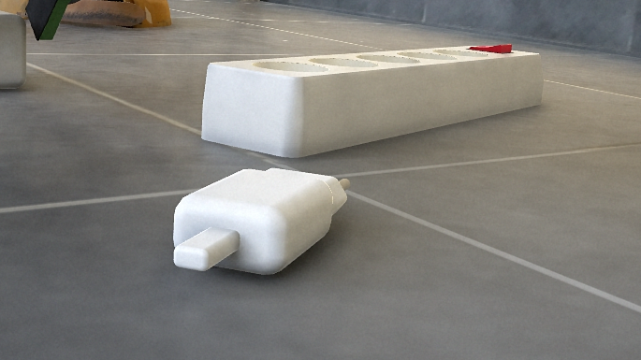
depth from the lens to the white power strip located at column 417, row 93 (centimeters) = 46.5
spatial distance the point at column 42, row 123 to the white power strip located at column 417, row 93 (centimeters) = 18.6
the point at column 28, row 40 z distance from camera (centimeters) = 77.0
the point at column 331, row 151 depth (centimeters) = 40.8
